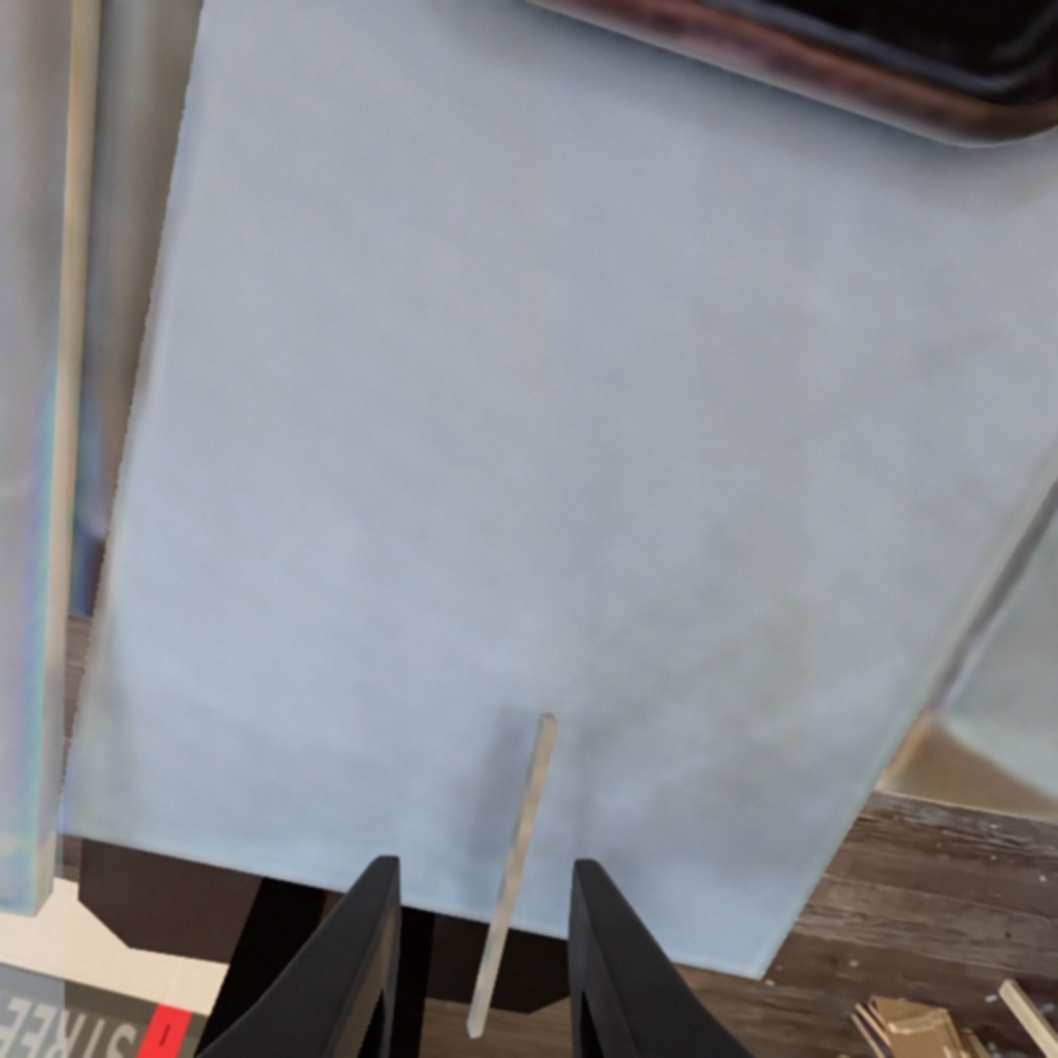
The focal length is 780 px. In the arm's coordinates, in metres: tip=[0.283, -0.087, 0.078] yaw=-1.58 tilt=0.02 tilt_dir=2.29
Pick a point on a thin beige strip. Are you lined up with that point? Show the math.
Thin beige strip: pixel (534, 776)
Going straight down, the gripper lands at: (488, 836)
Gap right in the image ~ 0.006 m
Gap up in the image ~ 0.013 m
Image right, in the arm's axes = (cos(yaw), sin(yaw)) = (cos(-1.58), sin(-1.58)) = (-0.009, -1.000)
Image up, in the arm's axes = (-sin(yaw), cos(yaw)) = (1.000, -0.009)
Move = gap right * image right + gap up * image up = 0.006 * (-0.009, -1.000) + 0.013 * (1.000, -0.009) = (0.013, -0.006) m
Target = tip + move = (0.283, -0.087) + (0.013, -0.006) = (0.296, -0.093) m
Distance to move = sqrt(0.013**2 + (-0.006)**2) = 0.014 m
Lined up (within 0.02 m)? 0.014 < 0.02, so yes
